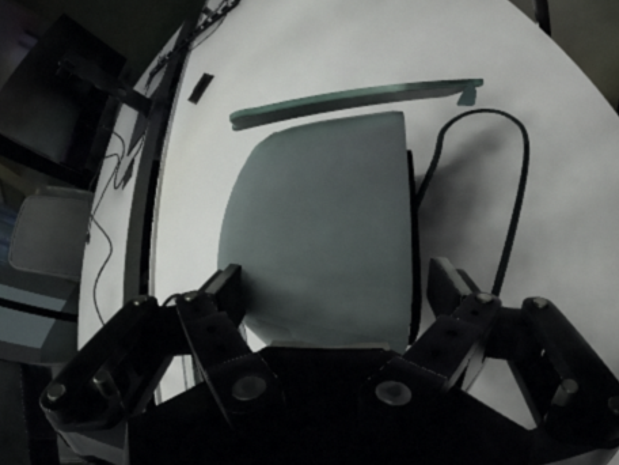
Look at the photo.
**Question:** i need the depth for the screen at pixel (73, 93)
Measure in mm. Reply in plain English.
**Answer:** The screen at pixel (73, 93) appears at a camera distance of 701 millimeters.

**Question:** Which is nearer to the camera, would you say: the point at (90, 121) or the grey curved shell at pixel (348, 210)? Reply in plain English.
**Answer:** Of the point at (90, 121) and the grey curved shell at pixel (348, 210), the lower depth value goes to the grey curved shell at pixel (348, 210).

**Question:** What's the depth of the point at (285, 375) in this frame (mm)? Reply in plain English.
**Answer:** The point at (285, 375) sits 66 millimeters from the camera.

**Question:** which one is more distant the point at (230, 89) or the point at (349, 363)
Reply in plain English.
**Answer:** Between the point at (230, 89) and the point at (349, 363), the one lying at greater depth is the point at (230, 89).

**Question:** The screen at pixel (73, 93) from the grey curved shell at pixel (348, 210), distance (mm)? Reply in plain English.
**Answer:** The actual distance between the screen at pixel (73, 93) and the grey curved shell at pixel (348, 210) is close to 1004 millimeters.

**Question:** Distance, the point at (596, 158) to the point at (360, 171) (mm)? Reply in plain English.
**Answer:** Between the point at (596, 158) and the point at (360, 171), the distance is 188 millimeters.

